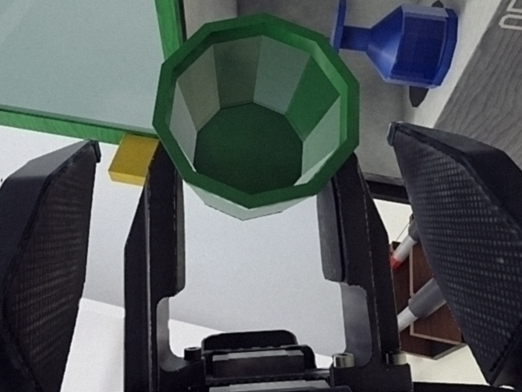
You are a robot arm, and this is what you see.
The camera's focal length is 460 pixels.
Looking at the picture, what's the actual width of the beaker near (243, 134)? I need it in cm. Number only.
4.8
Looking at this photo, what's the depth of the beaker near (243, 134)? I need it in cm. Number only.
14.7
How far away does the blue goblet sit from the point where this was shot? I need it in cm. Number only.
24.8
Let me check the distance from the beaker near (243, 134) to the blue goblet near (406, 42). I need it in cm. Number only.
14.5
